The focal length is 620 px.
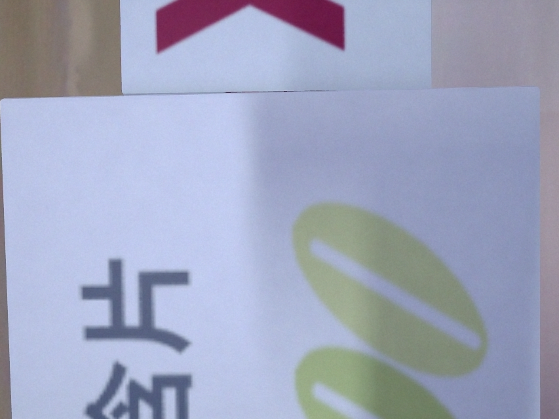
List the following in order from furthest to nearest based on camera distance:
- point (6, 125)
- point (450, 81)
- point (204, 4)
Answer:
point (450, 81), point (204, 4), point (6, 125)

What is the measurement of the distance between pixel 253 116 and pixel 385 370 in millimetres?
42

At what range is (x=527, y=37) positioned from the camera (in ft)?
0.660

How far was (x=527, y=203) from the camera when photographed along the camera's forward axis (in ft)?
0.299

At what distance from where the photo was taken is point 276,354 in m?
0.092

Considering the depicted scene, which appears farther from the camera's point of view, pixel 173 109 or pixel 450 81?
pixel 450 81

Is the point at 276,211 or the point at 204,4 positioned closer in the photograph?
the point at 276,211

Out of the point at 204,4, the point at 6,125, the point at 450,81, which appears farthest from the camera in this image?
the point at 450,81

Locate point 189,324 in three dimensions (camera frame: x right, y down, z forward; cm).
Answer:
(-1.3, 1.7, 9.1)

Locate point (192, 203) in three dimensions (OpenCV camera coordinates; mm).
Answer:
(-13, -1, 90)

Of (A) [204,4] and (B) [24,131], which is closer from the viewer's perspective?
(B) [24,131]

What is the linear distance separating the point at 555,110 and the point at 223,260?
0.499ft

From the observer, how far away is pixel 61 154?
90 millimetres

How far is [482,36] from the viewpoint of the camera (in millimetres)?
201

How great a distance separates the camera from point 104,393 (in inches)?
3.60

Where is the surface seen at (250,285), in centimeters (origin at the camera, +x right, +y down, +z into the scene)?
(-0.4, 1.1, 9.1)

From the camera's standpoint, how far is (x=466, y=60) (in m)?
0.201

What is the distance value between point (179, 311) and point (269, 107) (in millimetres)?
33

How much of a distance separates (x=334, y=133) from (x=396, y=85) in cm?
4.2

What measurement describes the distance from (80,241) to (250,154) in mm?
28

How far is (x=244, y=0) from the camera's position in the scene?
0.411 feet

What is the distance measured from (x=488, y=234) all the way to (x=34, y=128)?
68 millimetres

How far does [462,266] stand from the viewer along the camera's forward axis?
0.091 meters
